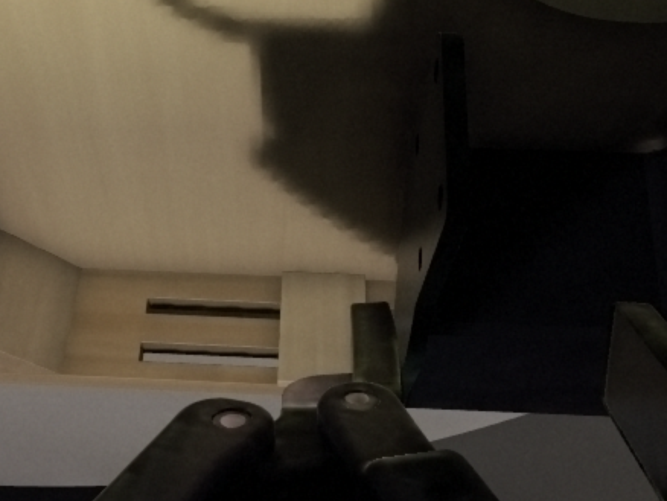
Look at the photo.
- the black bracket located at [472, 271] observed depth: 27.4 centimeters.
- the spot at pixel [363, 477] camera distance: 10.4 centimeters.
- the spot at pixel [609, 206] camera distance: 28.5 centimeters.
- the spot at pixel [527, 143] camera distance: 29.3 centimeters.
